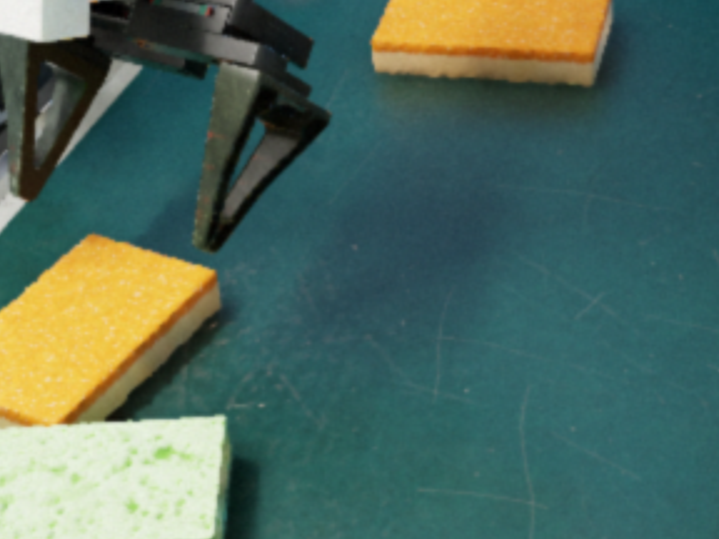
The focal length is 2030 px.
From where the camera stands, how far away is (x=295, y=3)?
3.611 ft

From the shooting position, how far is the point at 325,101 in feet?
3.33

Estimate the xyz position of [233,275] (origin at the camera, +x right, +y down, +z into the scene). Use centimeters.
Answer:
(-5.6, 0.3, 90.1)

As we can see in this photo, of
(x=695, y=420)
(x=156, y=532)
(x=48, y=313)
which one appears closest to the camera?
(x=156, y=532)

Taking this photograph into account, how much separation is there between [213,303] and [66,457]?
0.12 meters

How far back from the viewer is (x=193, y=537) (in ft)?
2.42

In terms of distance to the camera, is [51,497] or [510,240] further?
[510,240]

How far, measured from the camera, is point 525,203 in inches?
36.56

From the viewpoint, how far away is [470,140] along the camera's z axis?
975mm

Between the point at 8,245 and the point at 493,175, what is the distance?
226mm

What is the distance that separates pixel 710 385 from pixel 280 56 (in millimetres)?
217

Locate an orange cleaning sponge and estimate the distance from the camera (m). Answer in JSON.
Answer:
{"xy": [103, 288], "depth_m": 0.867}

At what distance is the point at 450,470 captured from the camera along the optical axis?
30.90 inches

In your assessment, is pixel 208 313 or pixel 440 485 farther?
pixel 208 313

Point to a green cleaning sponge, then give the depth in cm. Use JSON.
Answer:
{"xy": [166, 490], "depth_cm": 75.9}

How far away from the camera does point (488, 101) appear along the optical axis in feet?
3.29

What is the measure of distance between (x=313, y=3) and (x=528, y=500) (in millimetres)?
414

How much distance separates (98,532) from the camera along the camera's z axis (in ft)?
2.44

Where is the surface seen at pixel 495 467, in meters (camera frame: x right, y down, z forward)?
(0.053, 0.077, 0.784)
